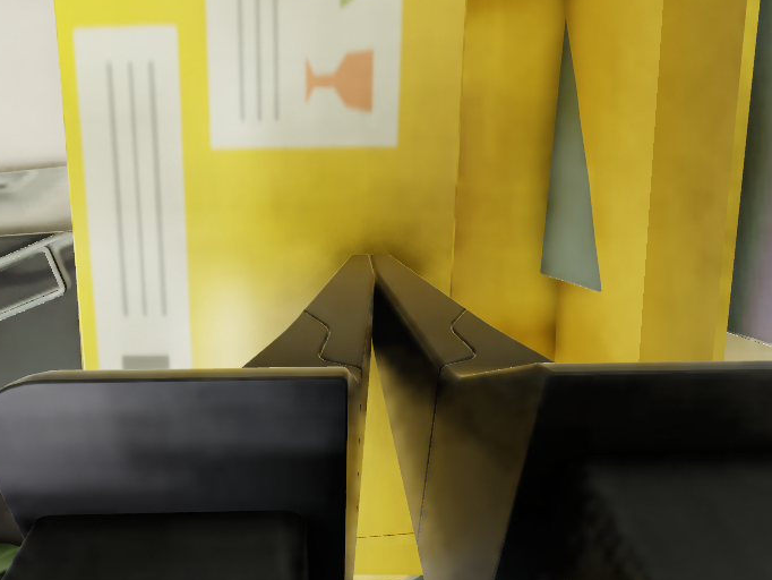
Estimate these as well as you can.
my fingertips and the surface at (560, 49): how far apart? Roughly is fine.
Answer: Approximately 14cm.
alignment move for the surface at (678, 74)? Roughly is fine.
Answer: Right: 9cm; up: 4cm.
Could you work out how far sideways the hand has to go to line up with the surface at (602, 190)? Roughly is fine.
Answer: Right: 9cm.
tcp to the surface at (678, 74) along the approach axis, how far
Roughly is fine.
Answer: Approximately 4cm.
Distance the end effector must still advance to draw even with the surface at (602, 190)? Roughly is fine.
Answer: Approximately 6cm.
